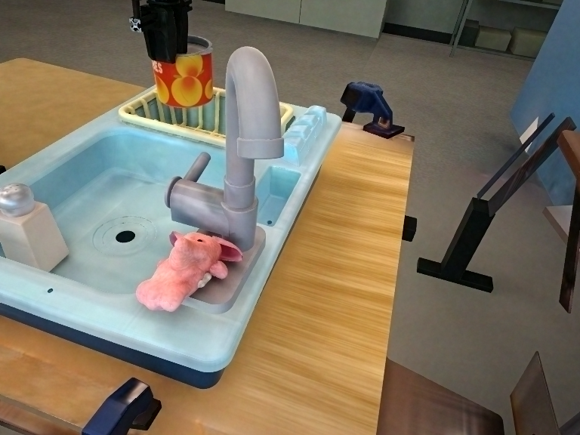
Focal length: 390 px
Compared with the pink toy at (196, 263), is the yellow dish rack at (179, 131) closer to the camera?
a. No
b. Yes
a

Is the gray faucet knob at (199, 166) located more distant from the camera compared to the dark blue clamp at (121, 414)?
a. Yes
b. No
a

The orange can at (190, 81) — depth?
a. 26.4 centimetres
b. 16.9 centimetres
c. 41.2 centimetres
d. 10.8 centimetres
c

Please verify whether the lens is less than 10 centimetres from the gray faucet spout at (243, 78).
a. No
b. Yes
a

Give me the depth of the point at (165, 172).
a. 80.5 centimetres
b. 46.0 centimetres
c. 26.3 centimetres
b

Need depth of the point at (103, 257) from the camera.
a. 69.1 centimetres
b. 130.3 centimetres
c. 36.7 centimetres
c

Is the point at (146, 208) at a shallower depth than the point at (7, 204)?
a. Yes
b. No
b

